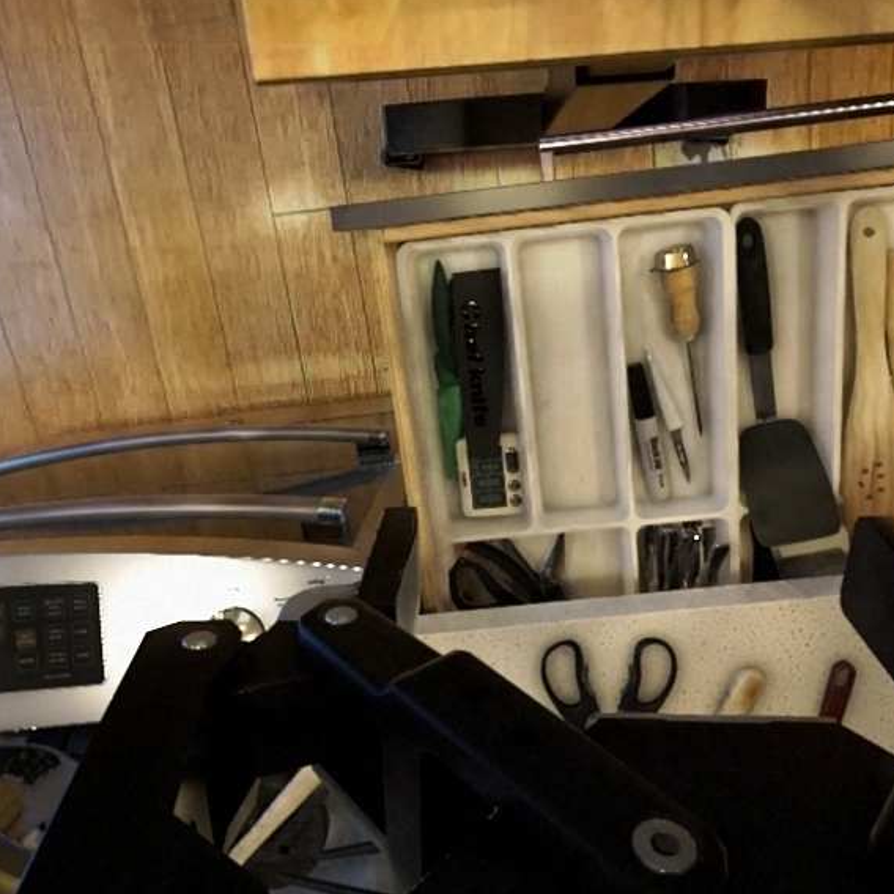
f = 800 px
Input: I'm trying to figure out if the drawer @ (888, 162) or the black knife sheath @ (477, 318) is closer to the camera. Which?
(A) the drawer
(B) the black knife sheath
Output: A
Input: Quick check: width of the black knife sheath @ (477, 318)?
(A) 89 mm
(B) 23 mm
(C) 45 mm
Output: C
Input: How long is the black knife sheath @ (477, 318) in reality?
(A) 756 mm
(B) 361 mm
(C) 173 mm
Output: C
